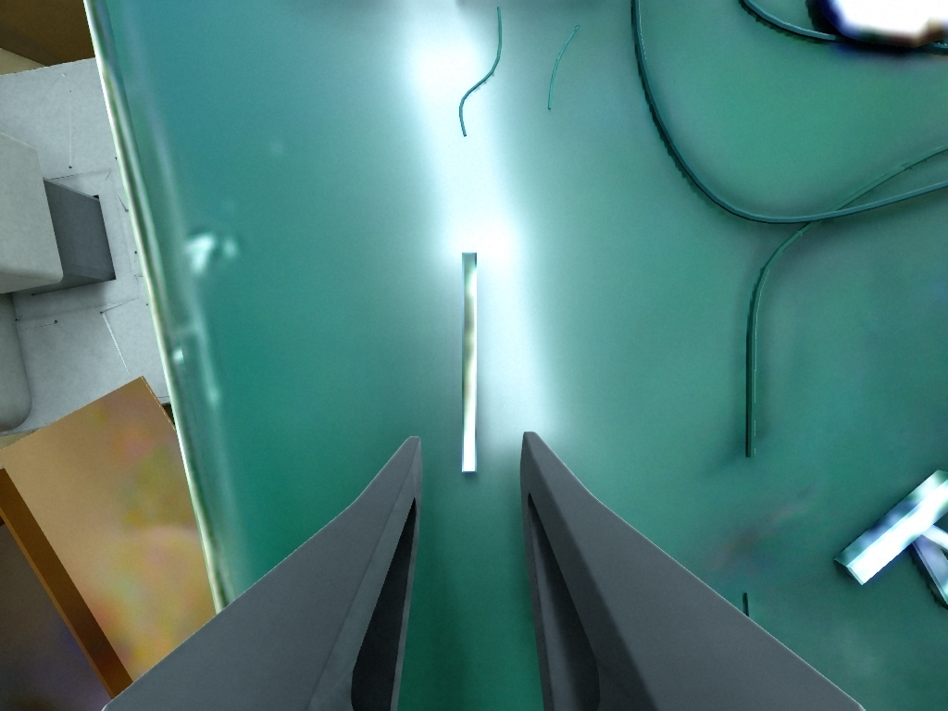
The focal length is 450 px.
Where's the thin stick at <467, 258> relative to you, gripper frame, all three ways? Reply in plain English.
Roughly 0.1 cm to the left, 2.8 cm up and 6.6 cm forward.

Where's point <762, 126> relative to you, gripper frame, all three ways? Reply in plain English.
Roughly 10.5 cm to the right, 6.7 cm up and 9.6 cm forward.

Where's the thin dark cable at <844, 39> relative to you, gripper frame, all three ways? Reply in plain English.
Roughly 13.3 cm to the right, 9.4 cm up and 10.9 cm forward.

Where's point <672, 533> relative to you, gripper frame, all three ways? Reply in plain English.
Roughly 7.4 cm to the right, 6.1 cm down and 2.1 cm forward.

Where's point <419, 255> relative to you, gripper frame, all three ways? Reply in plain English.
Roughly 1.8 cm to the left, 2.8 cm up and 7.2 cm forward.

